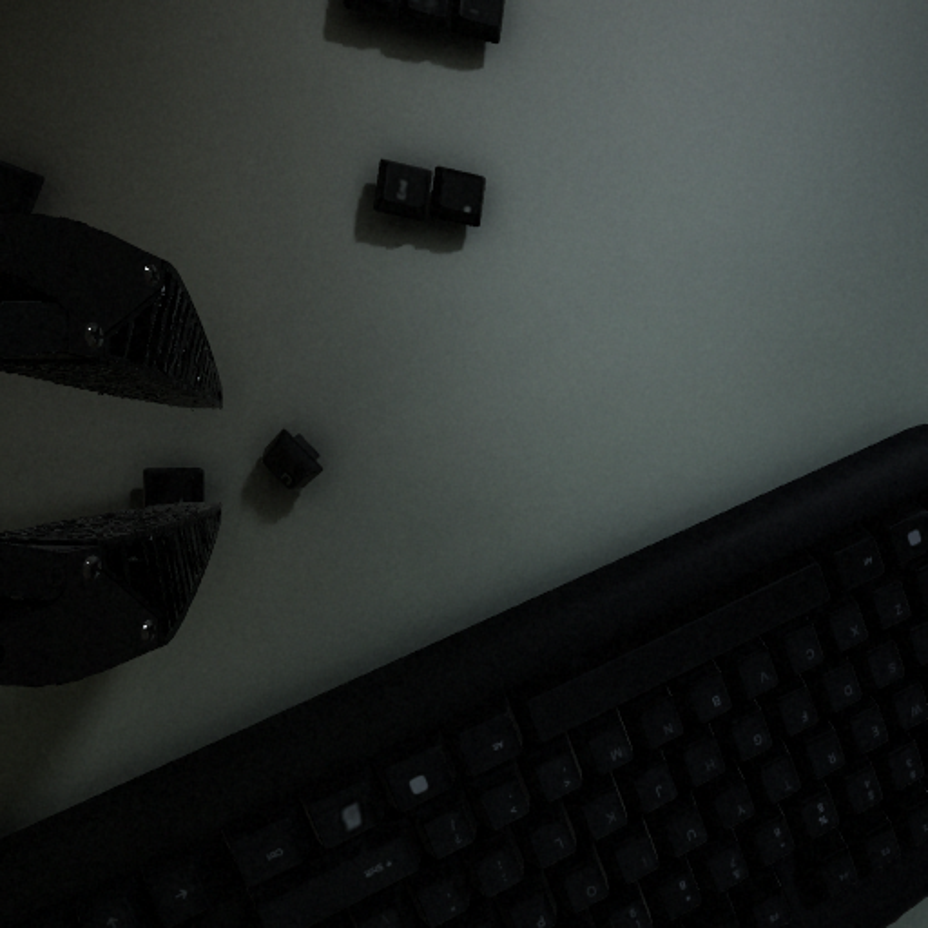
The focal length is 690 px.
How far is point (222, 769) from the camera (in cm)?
20.7
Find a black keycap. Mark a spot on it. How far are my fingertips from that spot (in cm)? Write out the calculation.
Where the fingertips would meet: pixel (207, 455), depth: about 19.8 cm
Black keycap: pixel (399, 193), depth: about 22.6 cm
Forward = object depth - fingertip depth = 22.6 - 19.8 = 2.8 cm
Right of the fingertips: about 5.3 cm
Down from the fingertips: about -8.7 cm
Straight-line distance = sqrt(forward^2 + right^2 + down^2) = sqrt(2.8^2 + 5.3^2 + (-8.7)^2) = 10.6 cm
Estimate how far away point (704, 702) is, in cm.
22.8
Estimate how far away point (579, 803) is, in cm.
22.0
